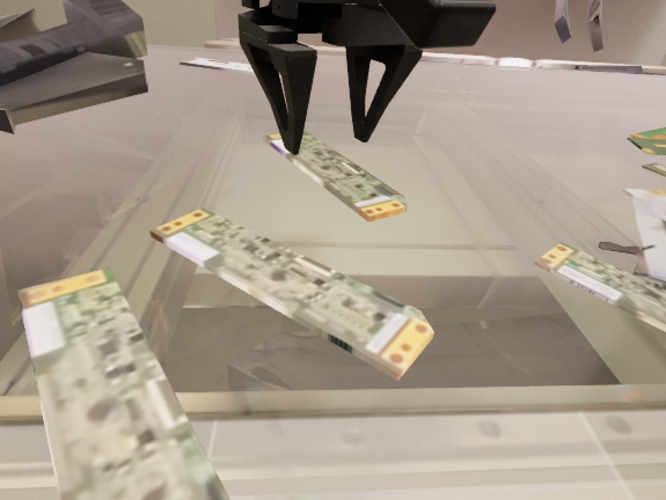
depth to the dark grey housing at pixel x=26, y=74	44.1 cm
the green board at pixel x=316, y=161 to point x=396, y=75 dist	8.6 cm
nearest to cam (point x=396, y=75|point x=87, y=23)	point x=396, y=75
3D dist point x=107, y=279 to the dark grey housing at pixel x=26, y=74	37.1 cm
camera depth of the green board at pixel x=316, y=161	33.2 cm
